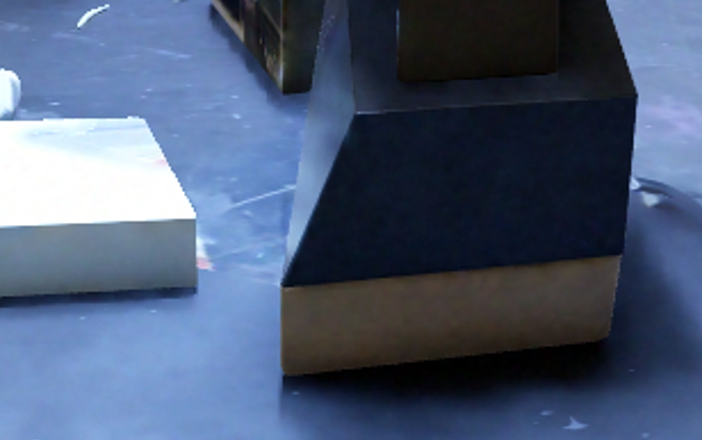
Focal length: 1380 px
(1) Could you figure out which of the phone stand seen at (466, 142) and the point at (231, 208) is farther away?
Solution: point at (231, 208)
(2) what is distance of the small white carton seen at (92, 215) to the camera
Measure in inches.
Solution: 10.7
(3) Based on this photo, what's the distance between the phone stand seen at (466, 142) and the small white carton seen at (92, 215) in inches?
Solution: 3.1
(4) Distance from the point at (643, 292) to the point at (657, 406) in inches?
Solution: 1.4
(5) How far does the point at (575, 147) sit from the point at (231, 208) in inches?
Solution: 3.7
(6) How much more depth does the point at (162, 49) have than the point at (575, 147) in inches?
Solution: 5.3
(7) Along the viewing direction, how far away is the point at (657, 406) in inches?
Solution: 10.0
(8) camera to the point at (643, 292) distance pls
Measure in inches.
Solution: 11.2
